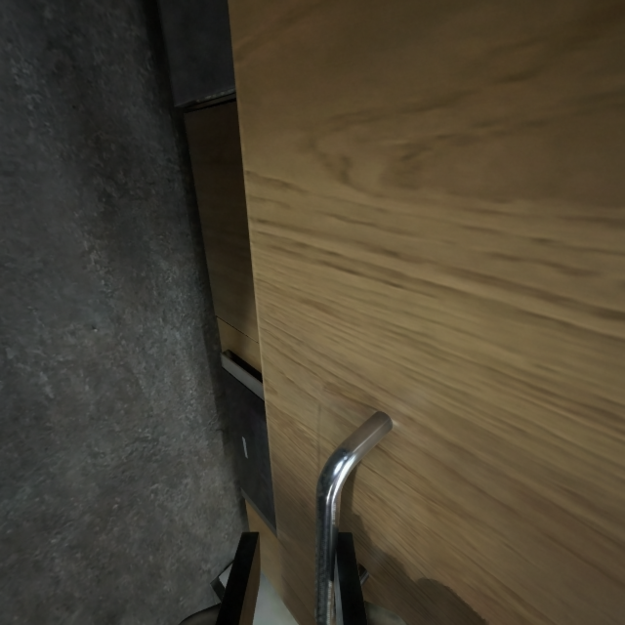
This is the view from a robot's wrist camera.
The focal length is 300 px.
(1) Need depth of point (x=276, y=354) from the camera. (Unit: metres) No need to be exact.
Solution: 0.14 m.
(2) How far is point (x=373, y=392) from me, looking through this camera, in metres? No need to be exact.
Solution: 0.10 m.
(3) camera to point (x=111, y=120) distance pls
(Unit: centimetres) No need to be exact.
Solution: 61 cm.
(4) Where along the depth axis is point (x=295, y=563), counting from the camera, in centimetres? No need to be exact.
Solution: 22 cm.
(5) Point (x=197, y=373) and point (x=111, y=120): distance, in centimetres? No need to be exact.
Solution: 67 cm.
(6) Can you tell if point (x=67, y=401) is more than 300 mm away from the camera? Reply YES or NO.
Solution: YES.
